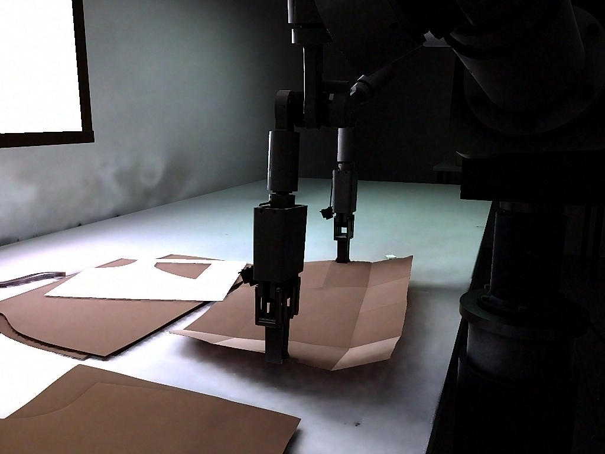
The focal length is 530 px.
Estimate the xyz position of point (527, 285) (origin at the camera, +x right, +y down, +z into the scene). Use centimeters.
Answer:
(28.1, 7.3, 66.7)

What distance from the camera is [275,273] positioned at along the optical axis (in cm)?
67.2

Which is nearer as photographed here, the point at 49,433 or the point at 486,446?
the point at 49,433

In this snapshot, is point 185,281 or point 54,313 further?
point 185,281

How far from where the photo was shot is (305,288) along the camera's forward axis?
1.124m

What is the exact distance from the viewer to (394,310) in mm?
920

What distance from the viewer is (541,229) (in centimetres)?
65.1

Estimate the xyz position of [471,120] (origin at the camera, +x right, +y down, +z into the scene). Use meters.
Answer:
(0.155, -0.098, 0.491)

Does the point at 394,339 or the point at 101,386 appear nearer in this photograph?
the point at 101,386

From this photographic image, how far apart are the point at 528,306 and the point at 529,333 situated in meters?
0.043

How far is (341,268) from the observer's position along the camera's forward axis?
1.191 m

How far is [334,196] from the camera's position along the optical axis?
1.173 metres

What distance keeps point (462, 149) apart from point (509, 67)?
0.409 feet

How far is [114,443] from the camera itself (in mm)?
591

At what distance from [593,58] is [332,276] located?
786 millimetres

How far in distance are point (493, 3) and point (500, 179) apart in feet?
0.978

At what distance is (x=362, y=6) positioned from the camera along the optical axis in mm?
308
